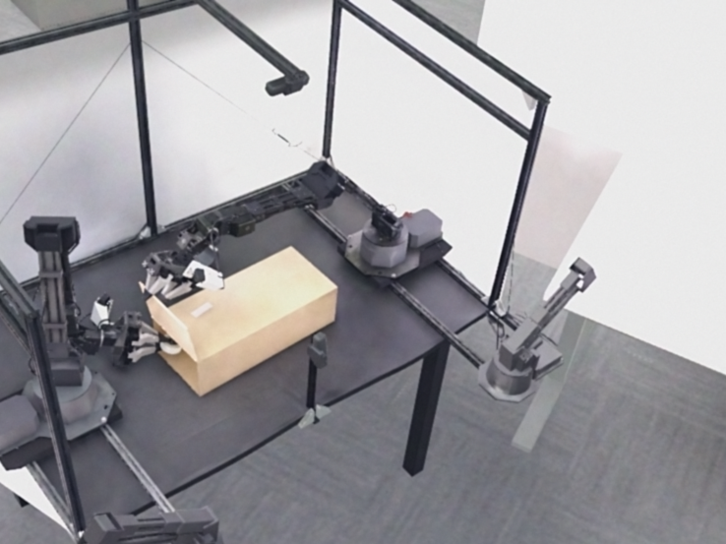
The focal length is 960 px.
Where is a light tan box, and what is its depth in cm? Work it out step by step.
Location: (268, 299)
Edges: (160, 355), (315, 267)
Apparent span = sqrt((315 - 160)^2 + (355 - 267)^2) = 178 px
Real span: about 43.7 cm
Depth = focal length * real span / apparent span = 960 * 43.7 / 178 = 235.7 cm
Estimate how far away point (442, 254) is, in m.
2.687
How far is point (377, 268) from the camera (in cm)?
259.7
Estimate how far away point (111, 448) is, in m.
2.140
